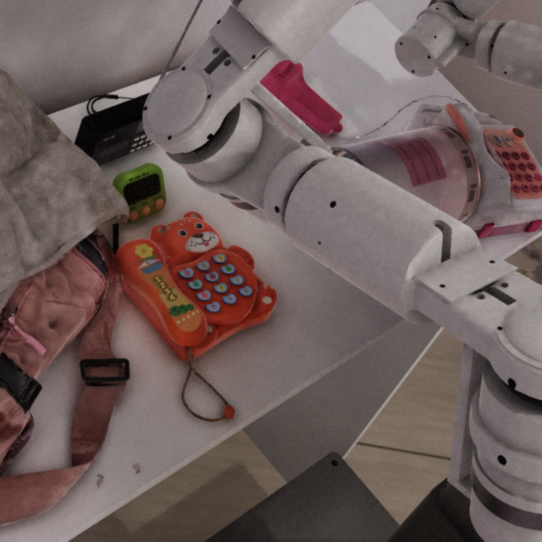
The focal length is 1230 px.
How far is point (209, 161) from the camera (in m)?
0.891
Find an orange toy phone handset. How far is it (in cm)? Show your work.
Location: (134, 260)
Edges: (127, 242), (196, 344)
Span in pixels = √((196 − 127)² + (344 − 242)²) = 123 px
Real span ≈ 13.3 cm
Depth = focal length × real span / span in pixels = 1230 × 13.3 / 123 = 133.0 cm
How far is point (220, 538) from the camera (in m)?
1.918
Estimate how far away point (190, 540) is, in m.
2.212
